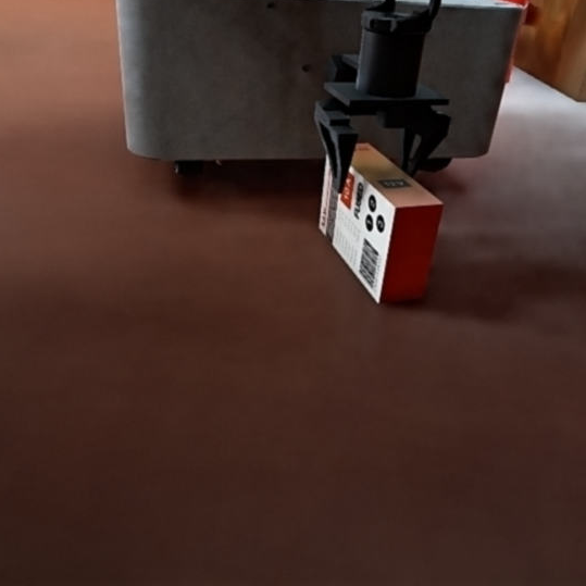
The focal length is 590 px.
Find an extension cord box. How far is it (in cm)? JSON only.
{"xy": [399, 210], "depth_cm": 52.8}
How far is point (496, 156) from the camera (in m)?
1.004
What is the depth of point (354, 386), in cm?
47.2
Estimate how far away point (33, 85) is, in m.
1.158
